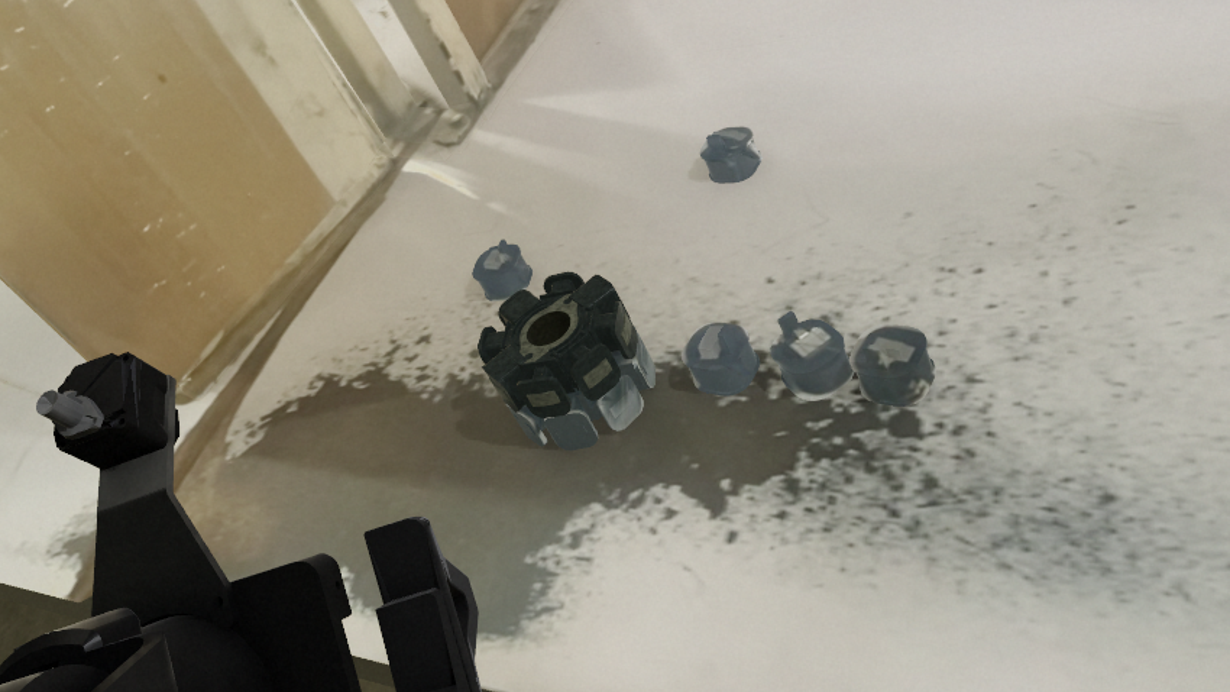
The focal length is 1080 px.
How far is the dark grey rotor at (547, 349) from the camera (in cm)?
54.4
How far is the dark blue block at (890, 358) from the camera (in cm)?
49.0
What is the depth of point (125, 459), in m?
0.324
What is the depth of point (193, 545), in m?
0.308
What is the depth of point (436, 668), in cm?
30.9
